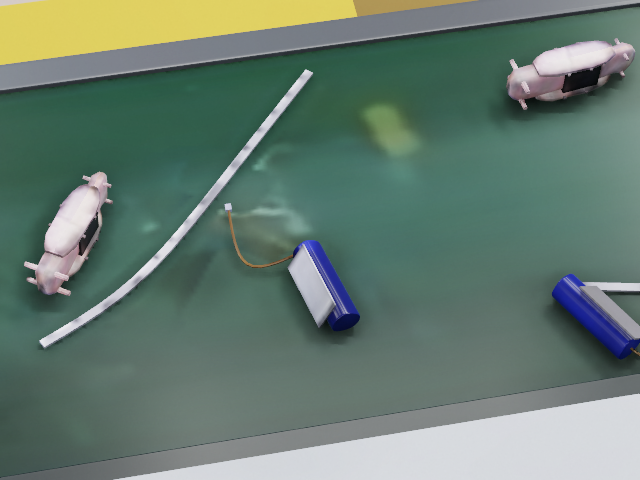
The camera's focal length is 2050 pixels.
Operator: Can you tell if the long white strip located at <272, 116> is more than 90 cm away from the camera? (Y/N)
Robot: Y
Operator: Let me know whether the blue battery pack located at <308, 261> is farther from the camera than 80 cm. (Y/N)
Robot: Y
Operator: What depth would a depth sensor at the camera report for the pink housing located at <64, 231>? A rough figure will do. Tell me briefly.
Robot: 133 cm or so.
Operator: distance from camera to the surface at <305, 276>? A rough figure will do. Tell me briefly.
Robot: Depth: 134 cm.
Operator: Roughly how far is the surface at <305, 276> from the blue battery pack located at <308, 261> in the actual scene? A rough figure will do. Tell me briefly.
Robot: ~1 cm
